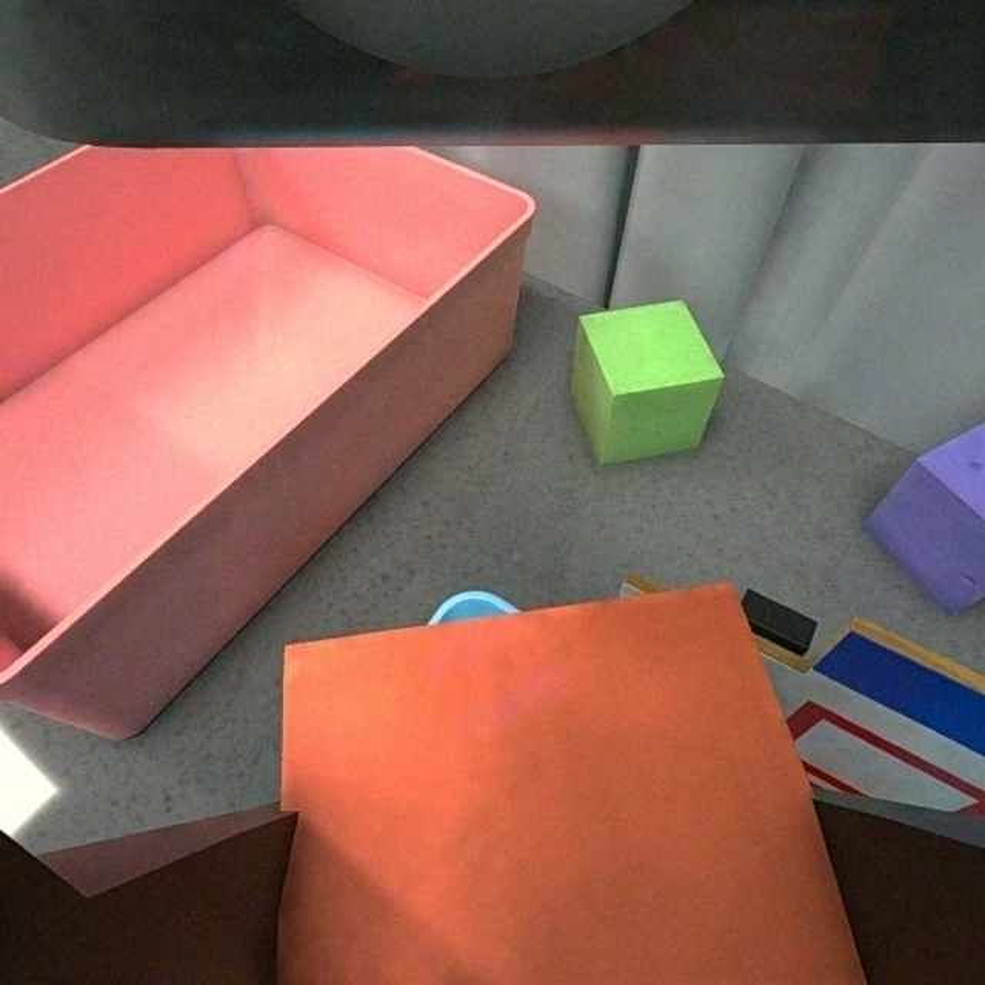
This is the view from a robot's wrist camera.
What horizontal-and-vertical displacement aligns the gripper with the green block seen at [617, 393]?
2.2 in to the right, 4.5 in up
How far should I advance the hand so its fingertips are level with the green block seen at [617, 393]?
9.5 in
